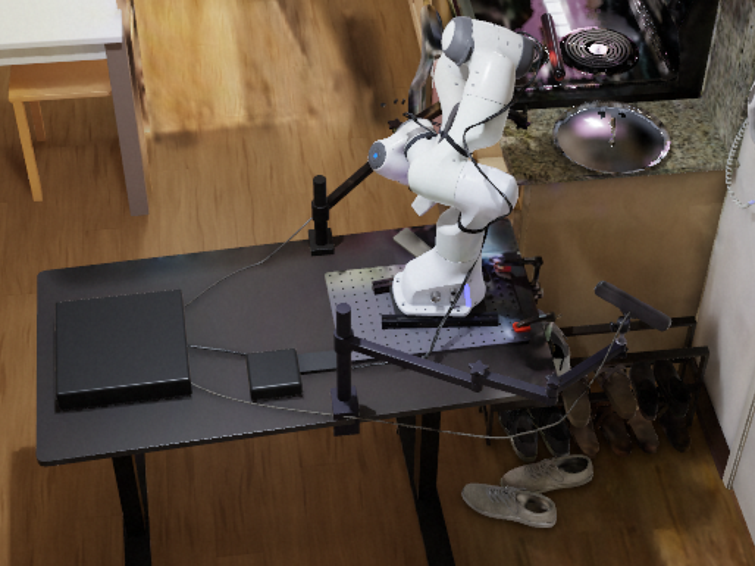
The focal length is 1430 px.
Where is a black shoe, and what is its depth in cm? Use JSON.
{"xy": [645, 397], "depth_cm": 413.4}
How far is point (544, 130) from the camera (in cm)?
390.4
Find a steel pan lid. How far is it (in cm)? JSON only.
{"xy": [630, 140], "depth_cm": 384.5}
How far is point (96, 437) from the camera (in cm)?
319.2
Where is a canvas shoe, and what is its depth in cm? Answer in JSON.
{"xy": [558, 472], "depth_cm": 409.1}
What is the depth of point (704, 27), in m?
3.85
